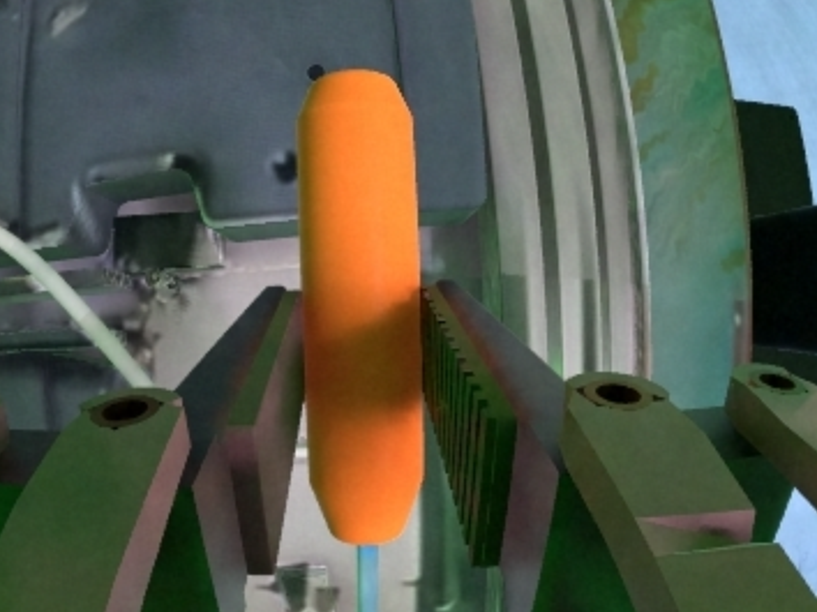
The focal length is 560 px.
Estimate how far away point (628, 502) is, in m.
0.029
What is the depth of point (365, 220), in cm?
9.6
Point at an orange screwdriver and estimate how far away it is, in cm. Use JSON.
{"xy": [338, 178], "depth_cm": 9.6}
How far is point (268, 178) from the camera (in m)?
0.183
